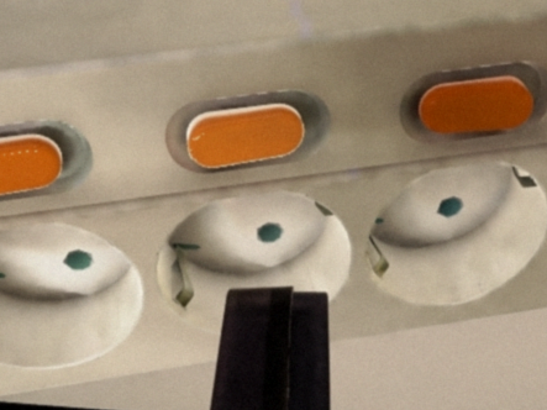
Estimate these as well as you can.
**Question:** Tell me how far into the scene point column 442, row 330 sits, measured from the camera.
**Answer:** 0.252m

**Question:** I want to know how far point column 432, row 116 is from point column 440, row 398.
**Answer:** 0.158m

**Question:** Based on this photo, what's the distance between point column 506, row 235 and point column 431, row 261?
**Answer:** 0.018m

**Question:** Of point column 506, row 235 and point column 440, row 398, which sits deeper in the scene?
**Answer:** point column 440, row 398

